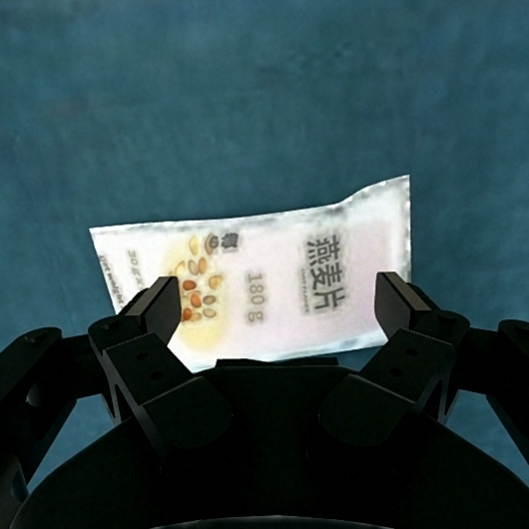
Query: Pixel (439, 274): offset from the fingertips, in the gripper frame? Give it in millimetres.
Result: right by 113 mm, down by 24 mm, forward by 77 mm
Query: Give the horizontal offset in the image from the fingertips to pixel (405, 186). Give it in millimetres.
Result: right by 82 mm
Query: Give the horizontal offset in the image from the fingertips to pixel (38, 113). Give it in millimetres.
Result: left by 146 mm
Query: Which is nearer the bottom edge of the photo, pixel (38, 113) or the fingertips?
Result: the fingertips
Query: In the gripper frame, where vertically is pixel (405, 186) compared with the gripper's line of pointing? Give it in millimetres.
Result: up by 37 mm
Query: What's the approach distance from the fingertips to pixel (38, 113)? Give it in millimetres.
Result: 75 mm
